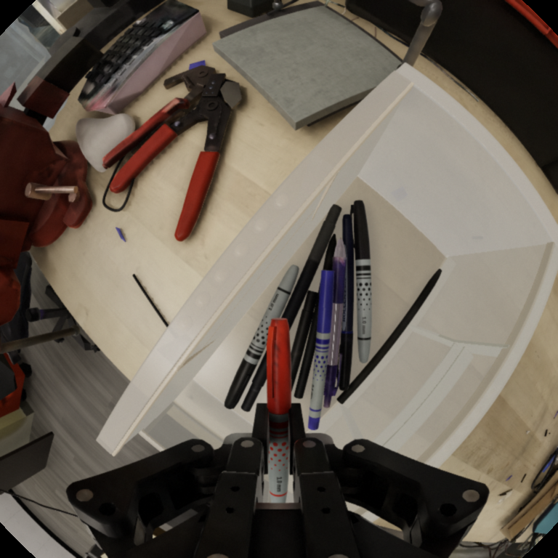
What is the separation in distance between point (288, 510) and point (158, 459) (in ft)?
0.157

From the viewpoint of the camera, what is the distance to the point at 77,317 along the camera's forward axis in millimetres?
217

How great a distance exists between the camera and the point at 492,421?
0.202 meters

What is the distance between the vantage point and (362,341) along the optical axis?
195 millimetres

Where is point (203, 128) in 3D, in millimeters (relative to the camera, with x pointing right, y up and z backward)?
(-75, 149, -215)

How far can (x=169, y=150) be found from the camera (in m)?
0.216

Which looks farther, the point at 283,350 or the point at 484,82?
the point at 484,82

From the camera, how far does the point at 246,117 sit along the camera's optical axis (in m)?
0.214

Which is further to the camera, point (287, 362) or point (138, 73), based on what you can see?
point (138, 73)

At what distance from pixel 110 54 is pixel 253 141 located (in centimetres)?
24.8

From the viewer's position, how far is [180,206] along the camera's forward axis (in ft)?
0.705

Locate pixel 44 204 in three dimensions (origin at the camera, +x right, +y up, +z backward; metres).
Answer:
(-0.264, 0.084, -0.192)

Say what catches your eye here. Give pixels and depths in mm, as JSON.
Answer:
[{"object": "electronic equipment", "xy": [168, 28], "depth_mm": 177}, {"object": "grey board", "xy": [285, 63], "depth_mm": 175}, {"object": "red handled pliers", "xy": [220, 115], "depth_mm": 202}, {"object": "marker", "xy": [364, 333], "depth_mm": 195}, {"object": "black pen", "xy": [302, 330], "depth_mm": 198}]

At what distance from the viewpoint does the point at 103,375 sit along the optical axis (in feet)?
3.830

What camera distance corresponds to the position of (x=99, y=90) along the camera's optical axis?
0.616 feet

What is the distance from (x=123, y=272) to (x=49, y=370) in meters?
1.852

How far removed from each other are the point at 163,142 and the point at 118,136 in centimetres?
6.4
